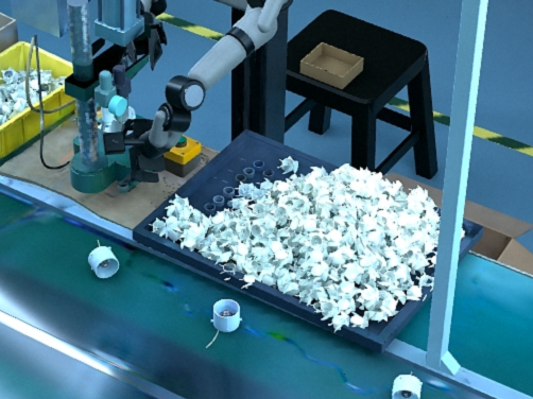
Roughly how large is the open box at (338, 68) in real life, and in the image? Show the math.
Real size ≈ 14.2 cm
Opposite edges: (307, 56), (356, 75)
Size in the image = √((356 - 307)² + (75 - 56)²) = 53 px
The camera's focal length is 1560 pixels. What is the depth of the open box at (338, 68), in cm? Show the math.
Depth = focal length × real size / size in the image = 1560 × 14.2 / 53 = 418.0 cm
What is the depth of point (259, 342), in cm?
298.4
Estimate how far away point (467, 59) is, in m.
2.446
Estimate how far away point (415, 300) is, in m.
3.012
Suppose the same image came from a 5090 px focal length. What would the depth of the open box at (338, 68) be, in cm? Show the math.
Depth = focal length × real size / size in the image = 5090 × 14.2 / 53 = 1363.7 cm
